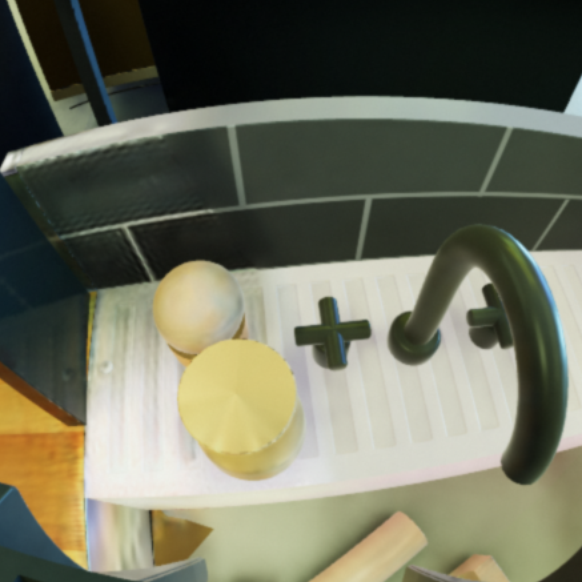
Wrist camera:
What's the camera depth reading for the point at (x=396, y=325)? Tell me briefly.
Looks like 19.9 cm.
Quick one: depth of the egg at (x=196, y=314)? Tell me briefly.
About 17.0 cm.
Tell me how far into the scene the point at (x=135, y=237) sits, measured from the camera. Tell me briefly.
It's 19.9 cm away.
Please report the distance between the lens and the long pale wooden cylinder at (x=349, y=581). Tell me briefly.
It's about 19.8 cm away.
